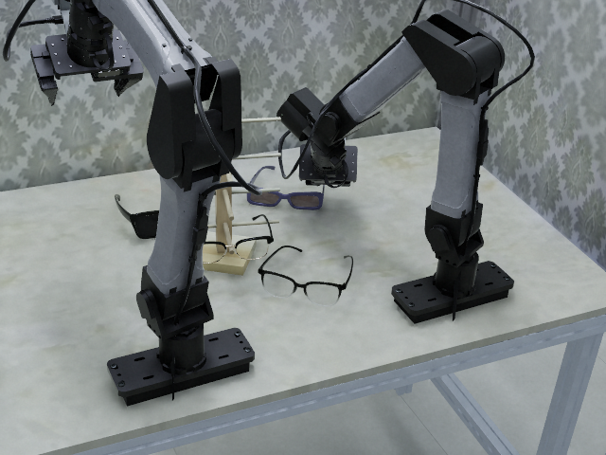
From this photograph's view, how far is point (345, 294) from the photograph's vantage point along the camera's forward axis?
1.43 metres

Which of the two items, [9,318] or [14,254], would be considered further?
[14,254]

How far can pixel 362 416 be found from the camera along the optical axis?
2.22 metres

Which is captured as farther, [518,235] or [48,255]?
[518,235]

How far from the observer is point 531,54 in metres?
1.17

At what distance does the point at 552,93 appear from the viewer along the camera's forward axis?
1672 millimetres

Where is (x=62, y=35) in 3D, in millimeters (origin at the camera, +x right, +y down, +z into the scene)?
(-325, -259, 1186)

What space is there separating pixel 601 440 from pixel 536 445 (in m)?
0.17

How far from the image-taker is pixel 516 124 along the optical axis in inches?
70.52

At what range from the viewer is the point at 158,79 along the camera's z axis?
3.179 feet

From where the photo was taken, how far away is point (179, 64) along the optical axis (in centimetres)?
94.9

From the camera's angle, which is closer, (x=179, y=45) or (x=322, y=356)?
(x=179, y=45)

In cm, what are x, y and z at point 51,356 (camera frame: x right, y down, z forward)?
(-36.3, 18.7, 126.5)

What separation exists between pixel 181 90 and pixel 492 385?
1.65m

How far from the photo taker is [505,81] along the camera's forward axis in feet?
5.92

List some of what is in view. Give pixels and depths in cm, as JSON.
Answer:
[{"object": "browline glasses", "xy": [259, 250], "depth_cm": 139.8}, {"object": "black framed clear glasses", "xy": [324, 293], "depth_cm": 137.9}, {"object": "purple sunglasses", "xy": [315, 200], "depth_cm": 162.9}, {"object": "black sunglasses", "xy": [146, 230], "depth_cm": 151.9}]

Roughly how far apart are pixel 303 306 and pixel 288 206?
30.4 cm

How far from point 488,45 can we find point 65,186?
856mm
